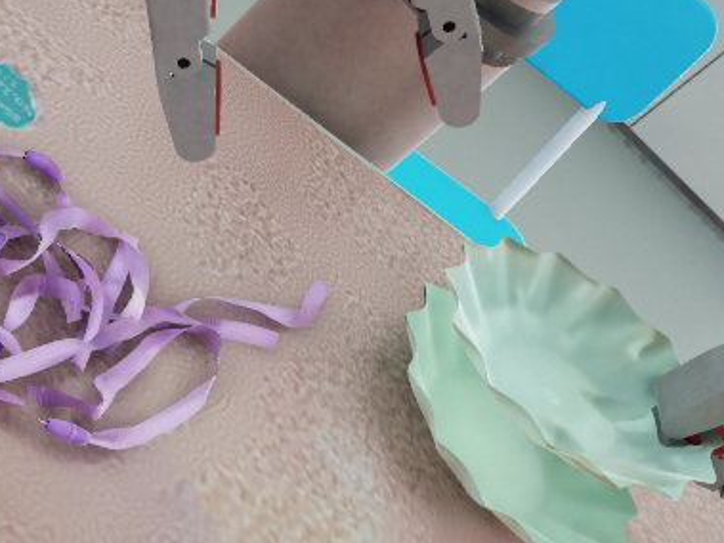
(1) distance from camera to the spot at (174, 450) in cm? Leave out the unit.
Solution: 67.8
(2) does the spot at (472, 50) exceed 100 cm in distance from the camera
Return a boolean.
Solution: False
(3) Is the spot at (167, 515) or is the spot at (14, 41) the farther one from the camera?
Solution: spot at (14, 41)
(4) If I'm looking through this camera, how far away is the pale green fluted dish at (566, 348) in cm? Leave out the unit.
Solution: 88.9
(5) For the log: distance between the pale green fluted dish at (566, 348) and the spot at (148, 138) in cm? Leave out the unit.
Solution: 28.4
(6) The spot at (136, 130) — depth in cm? Leave out the unit.
Solution: 80.8
(7) Tell me the distance from the viewpoint to the spot at (106, 71). Measure in cm. Leave out the unit.
Solution: 82.1
